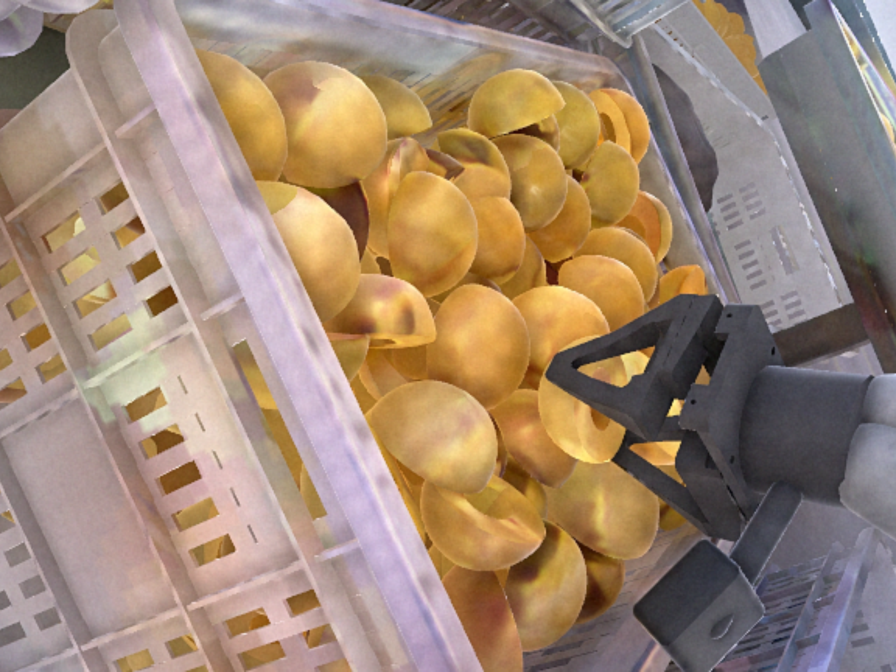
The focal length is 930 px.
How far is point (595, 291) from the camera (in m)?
0.558
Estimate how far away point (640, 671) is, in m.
0.425
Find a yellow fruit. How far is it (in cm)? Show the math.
Pixel: (442, 251)
Edge pixels: (432, 173), (432, 297)
Apparent size = 297 - 173 = 124 px
Physical size ≈ 6.0 cm
Depth = focal length · physical size / apparent size = 930 · 6.0 / 124 = 45.0 cm
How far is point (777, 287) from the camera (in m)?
1.325
